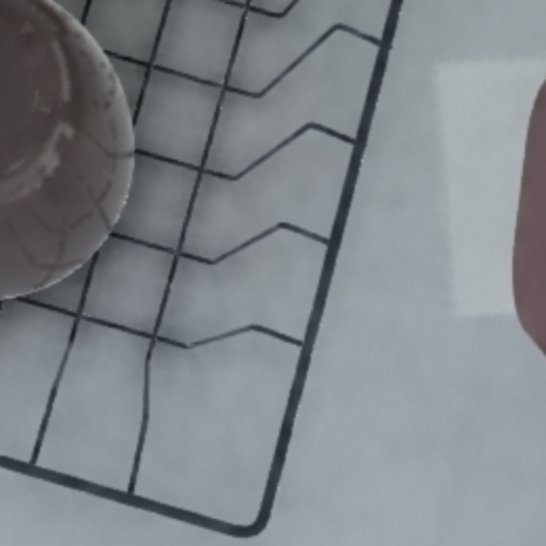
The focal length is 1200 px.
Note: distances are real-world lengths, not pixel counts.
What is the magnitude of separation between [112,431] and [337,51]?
0.533ft

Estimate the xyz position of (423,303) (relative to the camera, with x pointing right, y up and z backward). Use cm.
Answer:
(5.4, -1.1, -44.4)

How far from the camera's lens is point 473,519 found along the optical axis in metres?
0.433

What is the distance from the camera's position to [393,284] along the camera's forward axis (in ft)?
1.456

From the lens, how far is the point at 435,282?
44.6 cm

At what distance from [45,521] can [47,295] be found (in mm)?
81

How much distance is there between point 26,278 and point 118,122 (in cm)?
5.9

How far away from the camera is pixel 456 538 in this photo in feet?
1.414

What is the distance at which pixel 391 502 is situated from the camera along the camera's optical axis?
43.0 centimetres

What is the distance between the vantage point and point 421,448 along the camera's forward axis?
17.12 inches

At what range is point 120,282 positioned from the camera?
1.408ft

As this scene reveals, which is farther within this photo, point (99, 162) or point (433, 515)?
point (433, 515)

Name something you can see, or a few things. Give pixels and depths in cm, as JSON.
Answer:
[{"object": "brown cup", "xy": [1, 145], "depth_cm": 35.0}]

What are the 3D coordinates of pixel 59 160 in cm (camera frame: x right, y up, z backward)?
(-6.4, 3.4, -36.0)

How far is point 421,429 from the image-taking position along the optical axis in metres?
0.436

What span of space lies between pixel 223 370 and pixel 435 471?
8.4 centimetres
